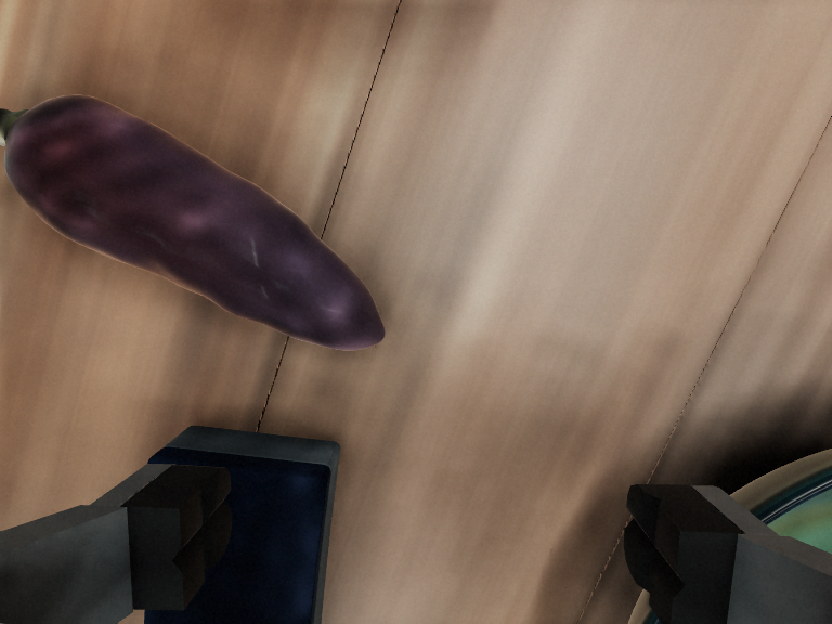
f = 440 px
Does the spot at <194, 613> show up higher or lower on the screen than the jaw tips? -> In the camera image, the spot at <194, 613> appears lower than the jaw tips.
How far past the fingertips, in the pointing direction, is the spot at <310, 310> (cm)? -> The spot at <310, 310>: 5.3 centimeters.
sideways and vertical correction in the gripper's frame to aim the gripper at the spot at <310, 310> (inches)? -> It's 1.4 inches left and 1.3 inches up.
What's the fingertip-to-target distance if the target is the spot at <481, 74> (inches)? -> Approximately 5.4 inches.
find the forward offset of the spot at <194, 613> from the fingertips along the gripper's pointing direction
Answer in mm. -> 56 millimeters in the pointing direction.
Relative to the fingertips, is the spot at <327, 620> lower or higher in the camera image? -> In the camera image, the spot at <327, 620> appears lower than the fingertips.
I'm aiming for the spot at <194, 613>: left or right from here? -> I'd say left.
